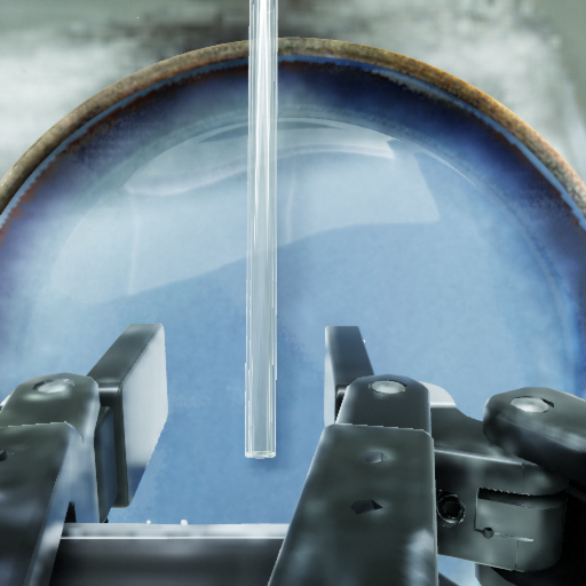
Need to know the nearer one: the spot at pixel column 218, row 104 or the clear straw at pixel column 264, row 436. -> That's the clear straw at pixel column 264, row 436.
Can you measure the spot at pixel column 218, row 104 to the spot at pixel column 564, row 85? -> Straight line: 125 mm.
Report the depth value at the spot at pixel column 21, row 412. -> The camera is 84 mm from the spot at pixel column 21, row 412.
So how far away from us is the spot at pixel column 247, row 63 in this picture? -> It's roughly 230 mm from the lens.
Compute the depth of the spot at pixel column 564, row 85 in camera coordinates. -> Close to 237 mm.
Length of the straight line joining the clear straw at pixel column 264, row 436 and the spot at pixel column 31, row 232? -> I'd say 104 mm.
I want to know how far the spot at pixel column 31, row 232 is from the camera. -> It's about 221 mm away.
